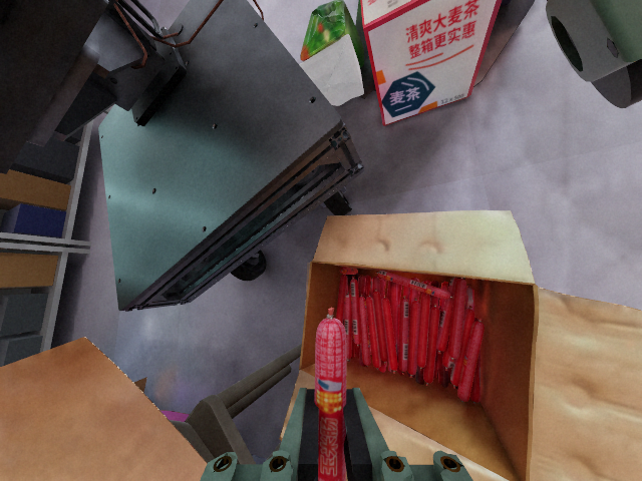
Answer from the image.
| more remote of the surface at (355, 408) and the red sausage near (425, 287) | The red sausage near (425, 287) |
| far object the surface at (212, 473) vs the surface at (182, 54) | The surface at (182, 54) |
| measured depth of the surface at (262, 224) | 40.3 cm |
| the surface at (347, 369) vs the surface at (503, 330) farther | The surface at (347, 369) |
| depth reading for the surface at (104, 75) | 25.5 cm |
